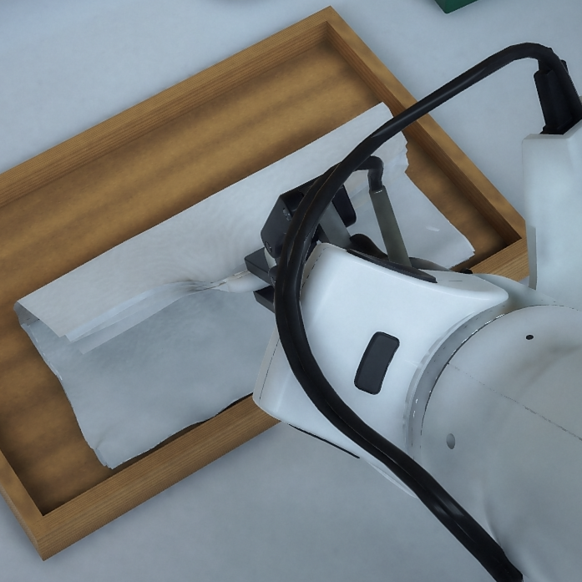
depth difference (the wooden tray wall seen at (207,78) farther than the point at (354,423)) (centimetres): 36
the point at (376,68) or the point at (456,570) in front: point at (456,570)
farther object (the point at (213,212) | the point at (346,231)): point at (213,212)
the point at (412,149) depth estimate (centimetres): 92
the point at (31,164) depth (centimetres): 89
